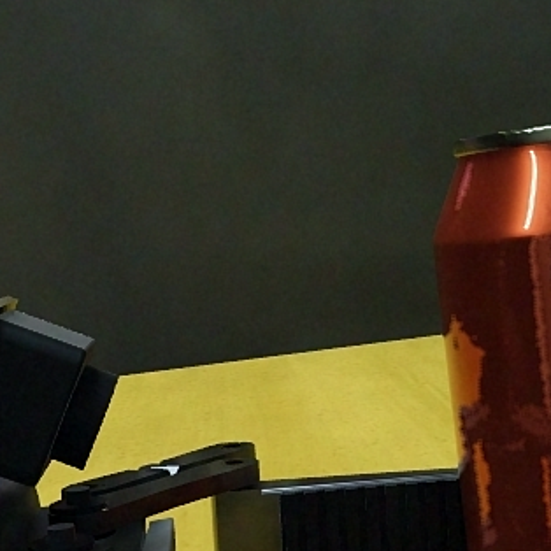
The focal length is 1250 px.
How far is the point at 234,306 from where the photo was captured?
92.9 cm

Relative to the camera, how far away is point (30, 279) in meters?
0.930

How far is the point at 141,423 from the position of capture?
2.241 ft

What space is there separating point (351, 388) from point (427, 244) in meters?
0.242

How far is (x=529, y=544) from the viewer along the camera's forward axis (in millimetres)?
202

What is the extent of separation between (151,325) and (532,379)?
0.744 metres

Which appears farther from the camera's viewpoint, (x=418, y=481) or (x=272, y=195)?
(x=272, y=195)

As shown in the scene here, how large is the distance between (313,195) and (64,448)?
70.6 centimetres

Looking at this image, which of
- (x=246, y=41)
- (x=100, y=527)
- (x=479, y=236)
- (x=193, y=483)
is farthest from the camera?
(x=246, y=41)

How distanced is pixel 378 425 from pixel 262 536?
333mm

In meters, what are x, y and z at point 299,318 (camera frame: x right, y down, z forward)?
(0.018, 0.032, 0.935)

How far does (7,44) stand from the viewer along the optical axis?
901mm

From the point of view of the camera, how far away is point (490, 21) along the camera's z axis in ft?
2.966

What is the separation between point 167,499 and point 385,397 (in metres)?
0.431

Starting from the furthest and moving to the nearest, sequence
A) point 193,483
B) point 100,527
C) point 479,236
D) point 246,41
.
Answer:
point 246,41
point 193,483
point 100,527
point 479,236

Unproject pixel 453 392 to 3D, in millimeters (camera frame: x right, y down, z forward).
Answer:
(31, 20, 218)

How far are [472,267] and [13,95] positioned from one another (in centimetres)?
74.8

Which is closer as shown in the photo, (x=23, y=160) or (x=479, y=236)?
(x=479, y=236)

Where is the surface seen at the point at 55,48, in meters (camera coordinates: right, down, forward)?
(-0.157, -0.163, 0.902)

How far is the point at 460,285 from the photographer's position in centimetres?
20.8

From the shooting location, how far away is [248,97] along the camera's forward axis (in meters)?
0.890

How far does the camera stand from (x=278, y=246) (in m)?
0.919
